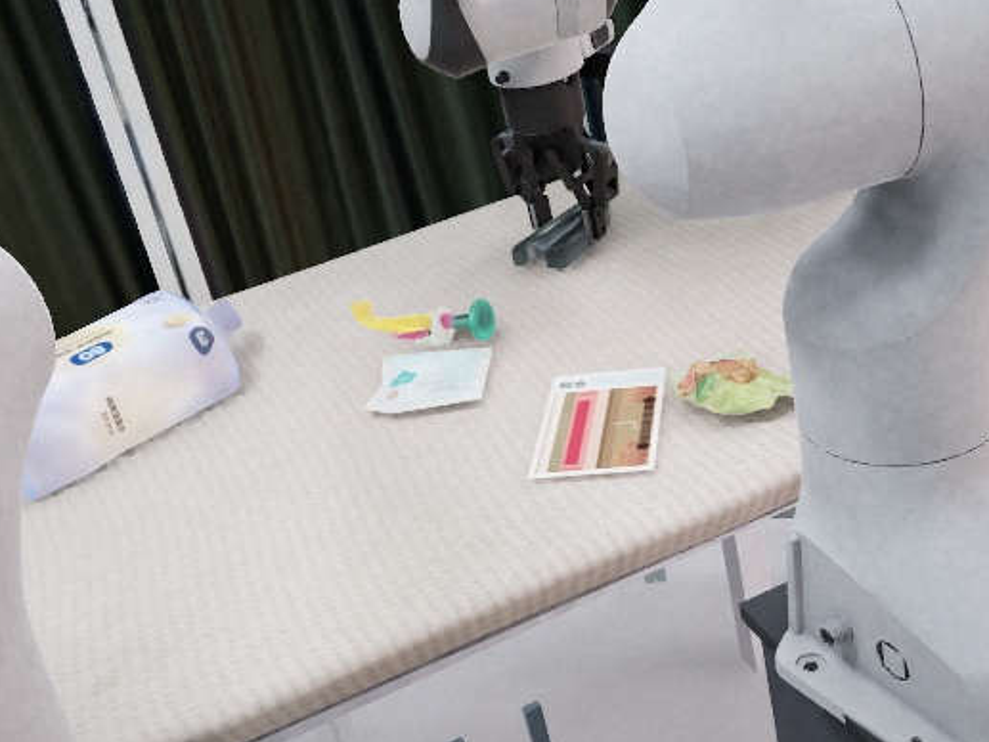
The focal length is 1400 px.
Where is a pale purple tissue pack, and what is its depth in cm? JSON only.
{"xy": [159, 385], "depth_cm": 118.0}
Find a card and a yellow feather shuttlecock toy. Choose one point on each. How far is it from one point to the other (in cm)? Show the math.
Card: pixel (620, 421), depth ≈ 105.5 cm
Yellow feather shuttlecock toy: pixel (475, 322), depth ≈ 120.0 cm
Offset in the image plane ≈ 13.3 cm
Depth offset = 120.0 - 105.5 = 14.5 cm
Distance = √(offset in the image plane² + depth offset²) = √(13.3² + 14.5²) = 19.7 cm
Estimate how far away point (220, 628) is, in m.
0.939
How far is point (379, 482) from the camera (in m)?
1.057
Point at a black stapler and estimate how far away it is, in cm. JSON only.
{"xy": [546, 245], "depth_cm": 132.5}
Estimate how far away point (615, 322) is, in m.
1.204
